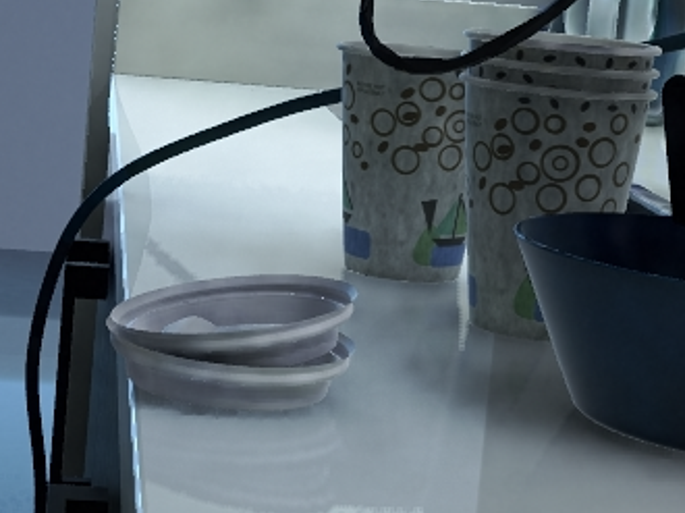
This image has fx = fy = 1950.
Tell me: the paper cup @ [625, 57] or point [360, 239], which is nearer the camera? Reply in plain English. Depth-wise, of the paper cup @ [625, 57] and point [360, 239], the nearer is the paper cup @ [625, 57].
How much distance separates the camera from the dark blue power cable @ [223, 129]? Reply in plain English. The z-distance from the camera to the dark blue power cable @ [223, 129] is 112.4 centimeters.
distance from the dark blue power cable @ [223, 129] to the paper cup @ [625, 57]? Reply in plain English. The Euclidean distance from the dark blue power cable @ [223, 129] to the paper cup @ [625, 57] measures 33.7 centimeters.
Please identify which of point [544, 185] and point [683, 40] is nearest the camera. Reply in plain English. In the comparison between point [544, 185] and point [683, 40], the closer to the camera is point [544, 185].
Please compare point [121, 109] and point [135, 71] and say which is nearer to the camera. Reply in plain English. Of point [121, 109] and point [135, 71], nearest the camera position is point [121, 109].
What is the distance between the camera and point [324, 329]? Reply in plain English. The camera depth at point [324, 329] is 70.2 centimeters.
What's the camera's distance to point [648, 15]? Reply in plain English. From the viewpoint of this photo, point [648, 15] is 188.3 centimeters away.
